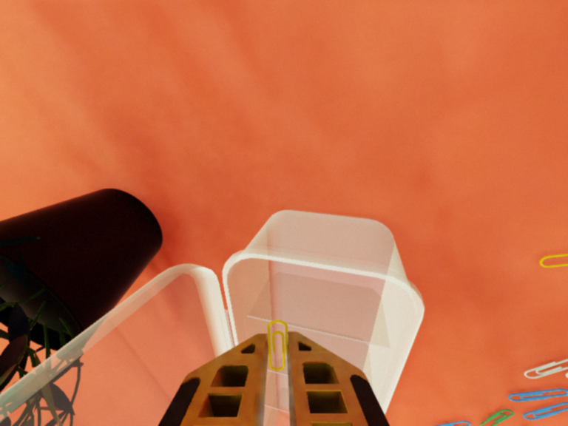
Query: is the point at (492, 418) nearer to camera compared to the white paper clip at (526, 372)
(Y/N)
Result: N
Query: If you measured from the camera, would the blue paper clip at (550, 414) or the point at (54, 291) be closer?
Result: the point at (54, 291)
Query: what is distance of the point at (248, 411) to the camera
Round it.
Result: about 7cm
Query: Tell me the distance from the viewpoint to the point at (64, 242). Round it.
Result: about 13cm
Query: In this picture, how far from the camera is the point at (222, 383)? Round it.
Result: about 9cm
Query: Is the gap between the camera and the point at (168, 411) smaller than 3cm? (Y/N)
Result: N
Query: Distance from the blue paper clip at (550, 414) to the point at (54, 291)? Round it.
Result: about 33cm
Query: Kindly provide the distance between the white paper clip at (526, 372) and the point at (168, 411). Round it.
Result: about 22cm
